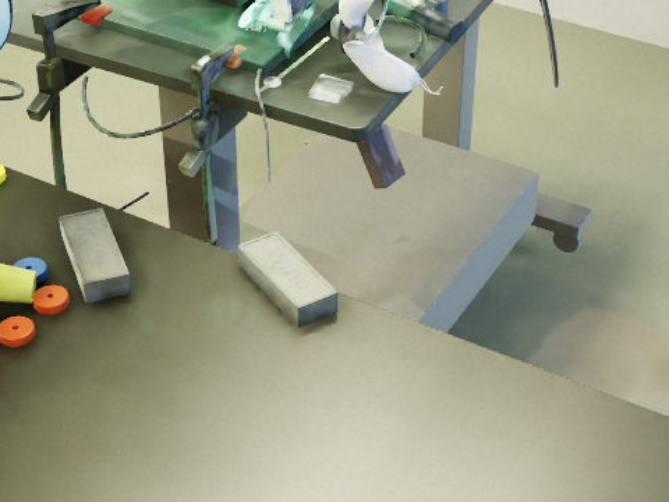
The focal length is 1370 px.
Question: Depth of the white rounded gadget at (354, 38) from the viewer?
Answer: That's 1.6 m.

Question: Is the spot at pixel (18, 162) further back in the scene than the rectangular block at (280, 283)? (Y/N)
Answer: Y

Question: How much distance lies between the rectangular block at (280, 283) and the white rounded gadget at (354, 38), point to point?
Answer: Roughly 0.3 m.

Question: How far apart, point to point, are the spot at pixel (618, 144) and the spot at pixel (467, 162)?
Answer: Just about 0.6 m.

